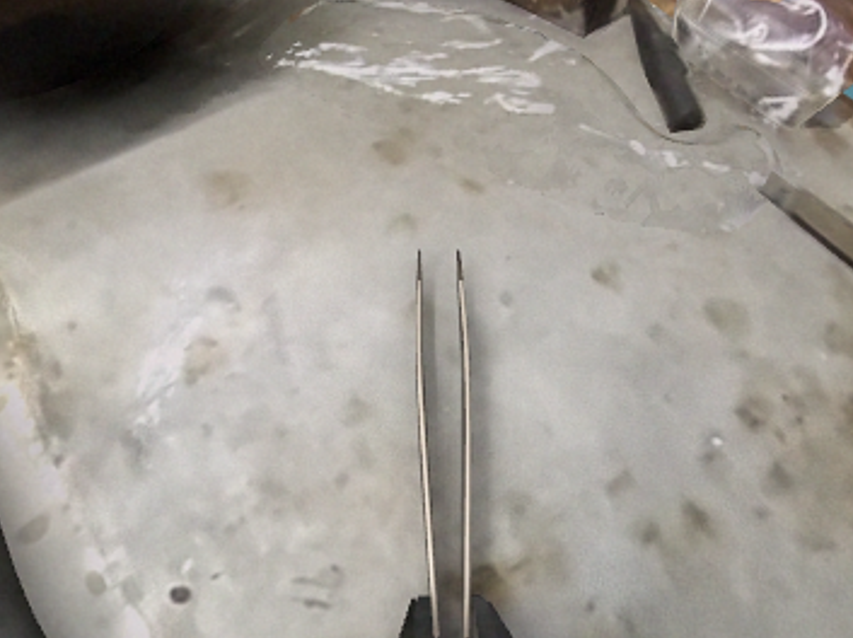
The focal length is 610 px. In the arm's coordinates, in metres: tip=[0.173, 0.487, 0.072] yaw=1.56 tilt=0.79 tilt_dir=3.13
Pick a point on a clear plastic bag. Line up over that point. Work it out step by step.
Clear plastic bag: pixel (851, 15)
Going straight down, the gripper lands at: (446, 603)
Offset right in the image ≈ 0.151 m
Offset up in the image ≈ 0.185 m
Image right, in the arm's axes = (cos(yaw), sin(yaw)) = (cos(1.56), sin(1.56)) = (0.011, 1.000)
Image up, in the arm's axes = (-sin(yaw), cos(yaw)) = (-1.000, 0.011)
Move = offset right × image right + offset up × image up = 0.151 × (0.011, 1.000) + 0.185 × (-1.000, 0.011) = (-0.183, 0.153) m
Goal = tip + move = (0.173, 0.487) + (-0.183, 0.153) = (-0.010, 0.640) m
Distance to move = √((-0.183)² + 0.153²) = 0.239 m
Already lined up (within 0.02 m)? 0.239 ≥ 0.02, so no
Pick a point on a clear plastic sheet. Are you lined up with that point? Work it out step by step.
Clear plastic sheet: pixel (602, 160)
Going straight down, the gripper lands at: (446, 603)
Offset right in the image ≈ 0.058 m
Offset up in the image ≈ 0.133 m
Image right, in the arm's axes = (cos(yaw), sin(yaw)) = (cos(1.56), sin(1.56)) = (0.011, 1.000)
Image up, in the arm's axes = (-sin(yaw), cos(yaw)) = (-1.000, 0.011)
Move = offset right × image right + offset up × image up = 0.058 × (0.011, 1.000) + 0.133 × (-1.000, 0.011) = (-0.132, 0.059) m
Goal = tip + move = (0.173, 0.487) + (-0.132, 0.059) = (0.041, 0.546) m
Distance to move = √((-0.132)² + 0.059²) = 0.145 m
Lined up (within 0.02 m)? 0.145 ≥ 0.02, so no
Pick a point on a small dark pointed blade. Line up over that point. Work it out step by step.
Small dark pointed blade: pixel (646, 22)
Going straight down, the gripper lands at: (446, 603)
Offset right in the image ≈ 0.090 m
Offset up in the image ≈ 0.211 m
Image right, in the arm's axes = (cos(yaw), sin(yaw)) = (cos(1.56), sin(1.56)) = (0.011, 1.000)
Image up, in the arm's axes = (-sin(yaw), cos(yaw)) = (-1.000, 0.011)
Move = offset right × image right + offset up × image up = 0.090 × (0.011, 1.000) + 0.211 × (-1.000, 0.011) = (-0.210, 0.092) m
Goal = tip + move = (0.173, 0.487) + (-0.210, 0.092) = (-0.037, 0.579) m
Distance to move = √((-0.210)² + 0.092²) = 0.229 m
Already lined up (within 0.02 m)? 0.229 ≥ 0.02, so no
